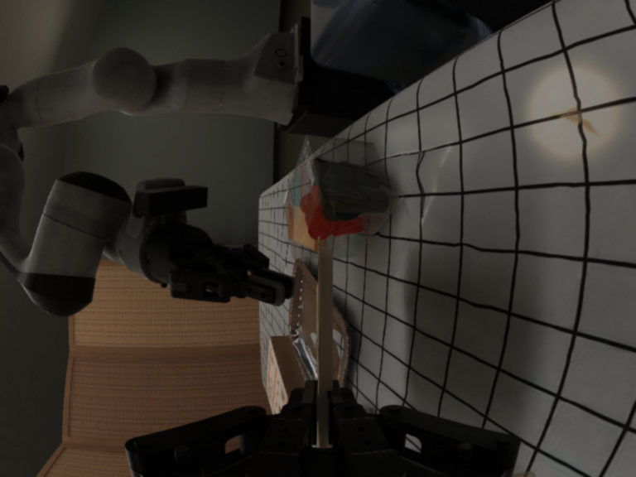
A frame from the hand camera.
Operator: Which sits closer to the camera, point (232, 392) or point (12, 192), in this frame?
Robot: Point (12, 192)
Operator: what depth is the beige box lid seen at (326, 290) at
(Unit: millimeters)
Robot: 142 mm
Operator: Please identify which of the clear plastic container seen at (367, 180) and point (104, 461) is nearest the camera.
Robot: The clear plastic container seen at (367, 180)
